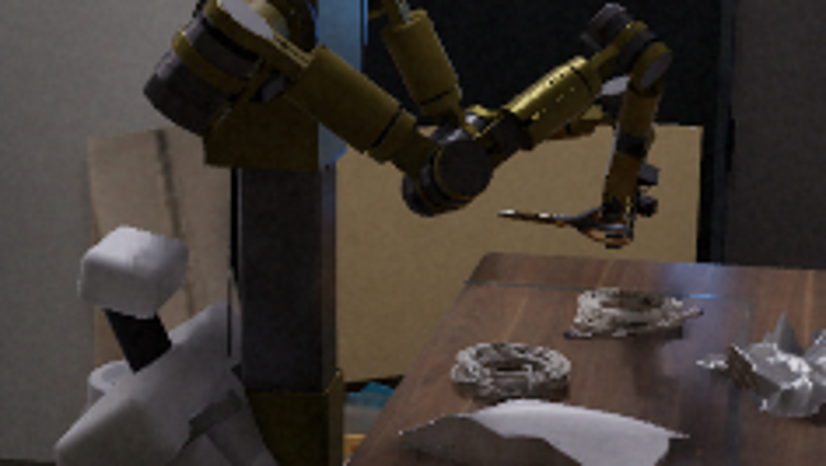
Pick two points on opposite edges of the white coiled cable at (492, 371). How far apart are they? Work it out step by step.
Physical size ~ 16.2 cm
Edges: (452, 371), (566, 371)
Apparent size = 566 - 452 = 114 px
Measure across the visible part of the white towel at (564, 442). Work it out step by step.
Physical size ~ 29.8 cm
Edges: (430, 422), (664, 458)
Apparent size = sqrt((664 - 430)**2 + (458 - 422)**2) = 237 px
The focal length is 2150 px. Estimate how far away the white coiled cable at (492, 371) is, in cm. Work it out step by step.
Distance = focal length * physical size / apparent size = 2150 * 16.2 / 114 = 305.5 cm
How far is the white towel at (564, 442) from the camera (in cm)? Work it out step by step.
Distance = focal length * physical size / apparent size = 2150 * 29.8 / 237 = 270.3 cm
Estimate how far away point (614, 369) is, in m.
3.10
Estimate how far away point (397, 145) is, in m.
2.71
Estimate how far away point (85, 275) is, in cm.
300.4
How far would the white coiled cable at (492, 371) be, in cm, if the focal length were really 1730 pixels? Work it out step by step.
Distance = focal length * physical size / apparent size = 1730 * 16.2 / 114 = 245.8 cm
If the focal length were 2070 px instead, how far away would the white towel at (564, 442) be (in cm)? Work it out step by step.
Distance = focal length * physical size / apparent size = 2070 * 29.8 / 237 = 260.3 cm
